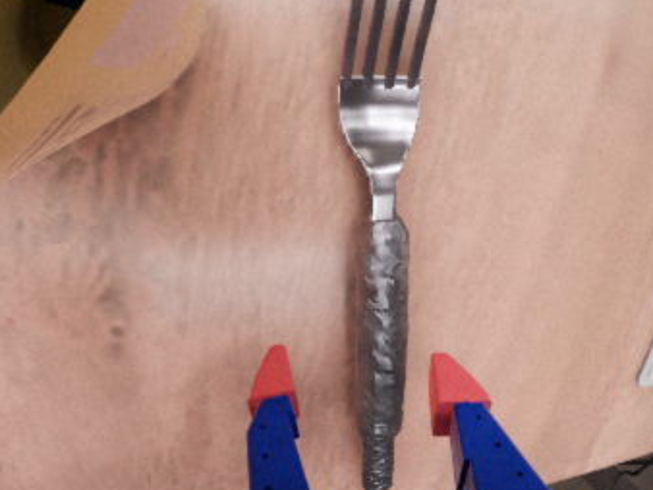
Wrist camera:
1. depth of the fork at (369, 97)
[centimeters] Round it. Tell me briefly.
Approximately 14 centimetres.
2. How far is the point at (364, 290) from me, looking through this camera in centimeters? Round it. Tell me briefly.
Maybe 16 centimetres.
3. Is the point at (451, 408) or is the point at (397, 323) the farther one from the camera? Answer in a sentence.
The point at (397, 323), it's more distant.
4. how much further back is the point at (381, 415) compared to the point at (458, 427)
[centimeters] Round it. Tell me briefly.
Something like 6 centimetres.
